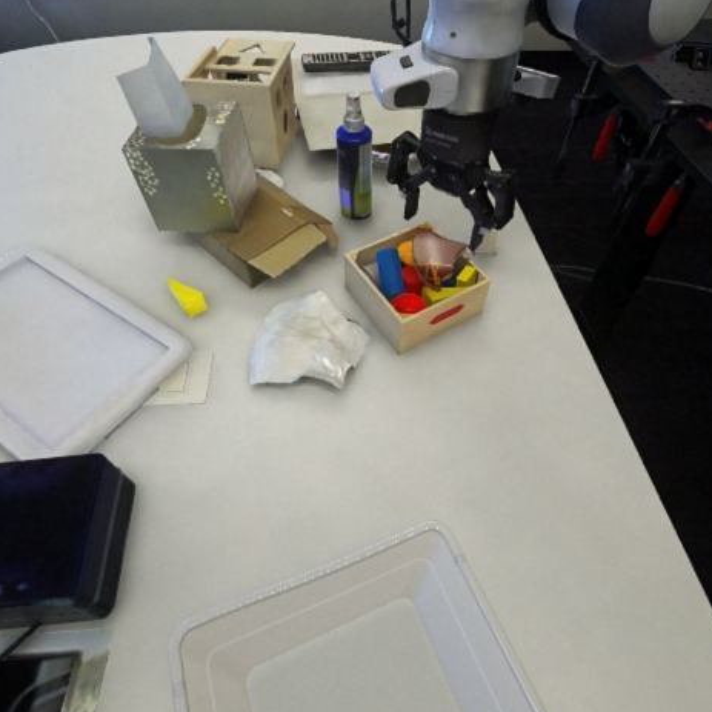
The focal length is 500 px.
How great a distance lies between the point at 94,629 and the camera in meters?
0.440

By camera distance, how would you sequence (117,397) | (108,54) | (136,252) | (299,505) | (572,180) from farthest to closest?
(572,180) → (108,54) → (136,252) → (117,397) → (299,505)

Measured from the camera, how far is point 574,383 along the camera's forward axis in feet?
1.908

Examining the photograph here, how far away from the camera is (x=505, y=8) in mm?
364

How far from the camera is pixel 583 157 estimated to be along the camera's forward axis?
218.2 centimetres

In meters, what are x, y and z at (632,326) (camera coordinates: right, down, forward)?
(0.896, -0.098, 1.600)

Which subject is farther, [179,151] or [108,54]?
[108,54]

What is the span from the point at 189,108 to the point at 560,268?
148.9 cm

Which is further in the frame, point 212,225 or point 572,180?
point 572,180

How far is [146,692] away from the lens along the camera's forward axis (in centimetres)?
41.7

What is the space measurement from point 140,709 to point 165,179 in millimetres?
522

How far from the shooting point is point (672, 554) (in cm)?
47.3

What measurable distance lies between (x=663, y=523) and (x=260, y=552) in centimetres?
38.1

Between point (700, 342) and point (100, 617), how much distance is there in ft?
5.699

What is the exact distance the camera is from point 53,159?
2.799ft

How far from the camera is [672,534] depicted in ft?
1.586

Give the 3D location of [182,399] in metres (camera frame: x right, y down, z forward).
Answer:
(-0.194, 0.046, 0.569)
